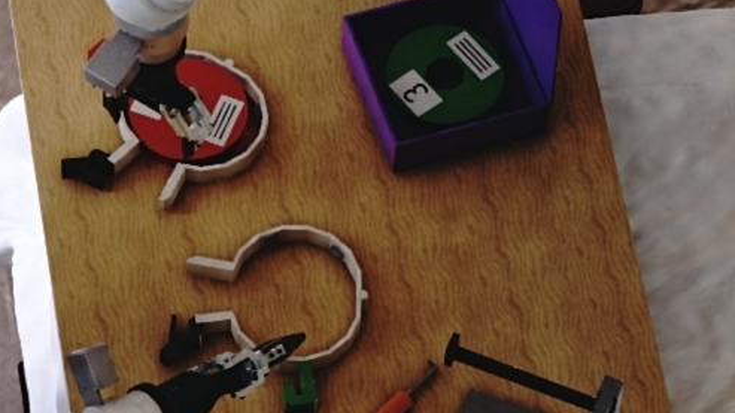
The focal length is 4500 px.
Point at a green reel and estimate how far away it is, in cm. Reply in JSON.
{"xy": [428, 51], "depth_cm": 480.0}
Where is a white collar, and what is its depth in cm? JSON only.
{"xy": [199, 173], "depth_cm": 473.4}
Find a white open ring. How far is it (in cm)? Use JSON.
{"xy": [307, 382], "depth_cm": 459.6}
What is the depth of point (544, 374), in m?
4.628
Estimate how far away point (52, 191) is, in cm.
474.2
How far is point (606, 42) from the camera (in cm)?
494.5
